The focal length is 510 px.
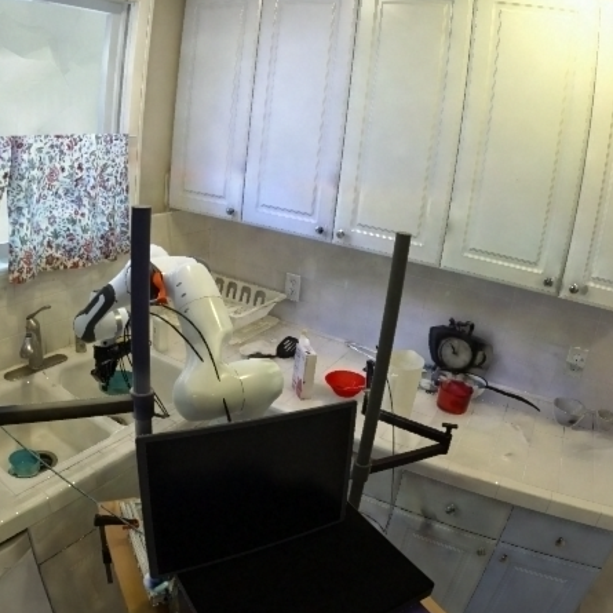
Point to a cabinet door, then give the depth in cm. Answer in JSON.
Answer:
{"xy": [385, 102], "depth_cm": 152.0}

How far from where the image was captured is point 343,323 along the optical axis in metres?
2.151

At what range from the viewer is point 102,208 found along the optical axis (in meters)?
1.685

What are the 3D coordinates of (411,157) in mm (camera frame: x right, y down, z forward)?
(329, -460, 1531)

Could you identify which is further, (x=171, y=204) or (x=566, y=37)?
(x=171, y=204)

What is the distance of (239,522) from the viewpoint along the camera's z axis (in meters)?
0.774

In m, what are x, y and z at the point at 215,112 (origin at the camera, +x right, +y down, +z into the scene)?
(-0.346, -0.736, 1.834)

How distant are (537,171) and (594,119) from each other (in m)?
0.233

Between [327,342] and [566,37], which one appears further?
[327,342]

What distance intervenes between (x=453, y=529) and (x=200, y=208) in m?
1.490

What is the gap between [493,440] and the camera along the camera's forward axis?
1.530m

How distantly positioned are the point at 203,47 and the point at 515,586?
7.264 feet

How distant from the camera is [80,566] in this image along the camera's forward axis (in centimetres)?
122.3

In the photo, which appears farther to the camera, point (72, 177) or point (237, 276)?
point (237, 276)

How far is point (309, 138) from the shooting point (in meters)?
1.680

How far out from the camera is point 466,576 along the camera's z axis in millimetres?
1460

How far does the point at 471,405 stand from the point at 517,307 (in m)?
0.394

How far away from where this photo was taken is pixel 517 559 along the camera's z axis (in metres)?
1.359
